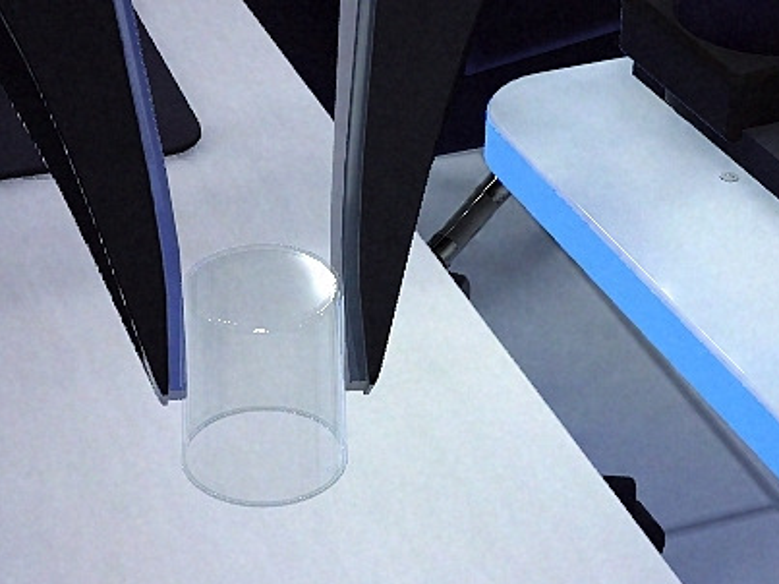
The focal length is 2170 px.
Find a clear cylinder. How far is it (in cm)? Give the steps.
Position in the image: (298, 434)
Edges: (263, 243), (263, 508)
Size in the image = 508 − 243 = 265 px
Real size ≈ 3.2 cm
Depth = focal length × real size ÷ size in the image = 2170 × 3.2 ÷ 265 = 26.2 cm
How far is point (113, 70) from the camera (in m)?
0.25
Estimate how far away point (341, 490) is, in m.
0.50
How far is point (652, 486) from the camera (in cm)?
172.7
